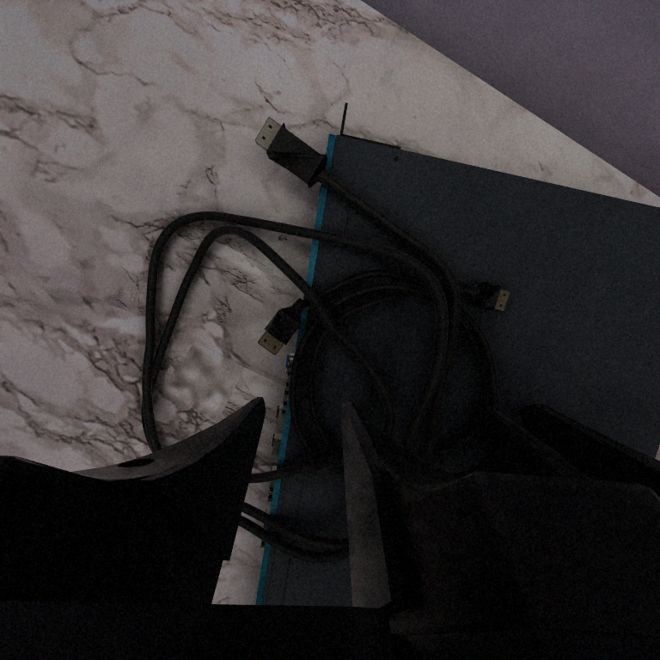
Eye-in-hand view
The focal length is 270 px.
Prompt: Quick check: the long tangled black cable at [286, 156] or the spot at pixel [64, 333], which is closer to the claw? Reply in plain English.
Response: The long tangled black cable at [286, 156] is closer.

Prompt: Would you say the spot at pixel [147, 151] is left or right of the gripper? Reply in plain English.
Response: Hmm, left.

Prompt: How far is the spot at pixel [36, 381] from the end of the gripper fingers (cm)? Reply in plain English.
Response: That's about 23.4 cm.

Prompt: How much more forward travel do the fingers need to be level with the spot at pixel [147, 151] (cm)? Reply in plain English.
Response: I'd say 15.7 cm.

